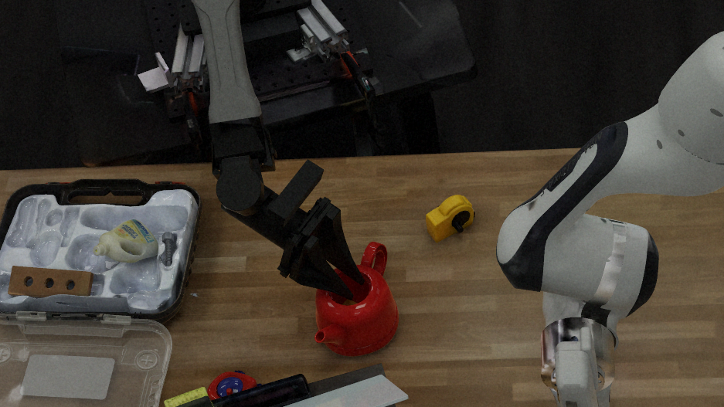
Question: Looking at this photo, what's the depth of the yellow toy tape measure at (x=449, y=215) in metres? Reply in plain English.
Answer: 2.60 metres, roughly.

Question: Depth to the spot at pixel (x=356, y=167), please. (Unit: metres) Reply in plain English.
Answer: The spot at pixel (x=356, y=167) sits about 2.73 metres away.

Question: How far is the yellow toy tape measure at (x=449, y=215) away from the spot at pixel (x=694, y=329) in metres? Reply in plain English.
Answer: Estimated: 0.37 metres.

Question: Camera distance of the pale yellow bottle at (x=147, y=247) in metres? Reply in plain English.
Answer: Roughly 2.62 metres.

Question: Let me know the depth of the spot at pixel (x=704, y=199). (Unit: metres) Reply in plain English.
Answer: Estimated at 2.62 metres.

Question: Range to the spot at pixel (x=147, y=140) in metres? Reply in plain English.
Answer: Roughly 2.81 metres from the viewpoint.

